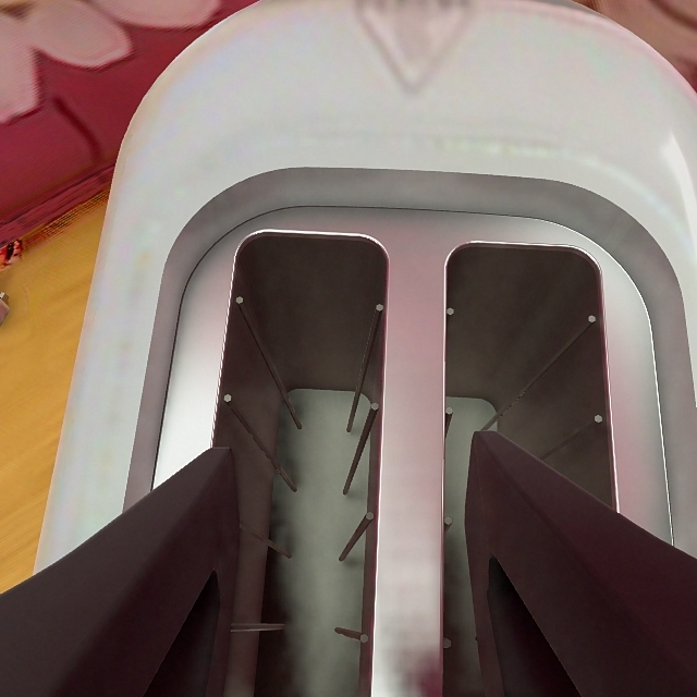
nearest pick (pixel (646, 109), pixel (449, 486)): Pixel (646, 109).
camera range to pixel (614, 101): 14.3 centimeters.
farther of pixel (419, 320) and pixel (460, 454): Pixel (460, 454).
lens-to-pixel (407, 94) distance: 14.3 centimeters.
d(pixel (614, 101), pixel (449, 486)): 13.3 centimeters.
pixel (112, 215) depth value: 13.9 centimeters.
pixel (646, 109) distance from pixel (460, 454): 12.9 centimeters.
